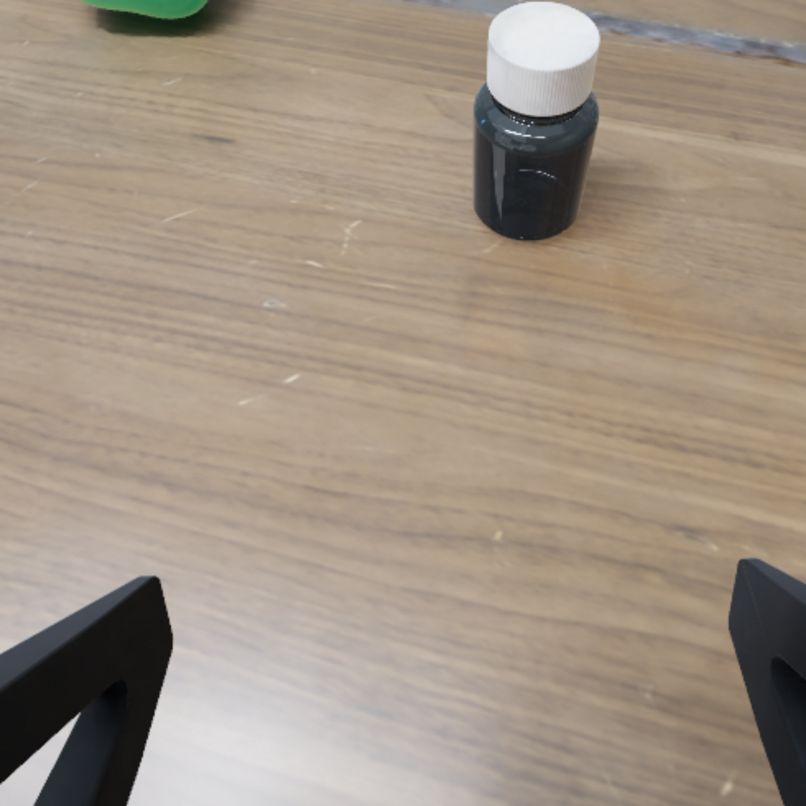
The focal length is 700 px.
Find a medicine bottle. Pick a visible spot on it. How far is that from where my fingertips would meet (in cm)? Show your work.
Where the fingertips would meet: pixel (454, 598), depth: about 11.0 cm
Medicine bottle: pixel (540, 196), depth: about 26.4 cm
Ahead = object depth - fingertip depth = 26.4 - 11.0 = 15.4 cm
Right of the fingertips: about 2.6 cm
Down from the fingertips: about -10.0 cm
Straight-line distance = sqrt(ahead^2 + right^2 + down^2) = sqrt(15.4^2 + 2.6^2 + (-10.0)^2) = 18.5 cm
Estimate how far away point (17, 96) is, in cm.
33.0
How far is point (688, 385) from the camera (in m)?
0.257
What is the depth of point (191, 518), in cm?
22.7
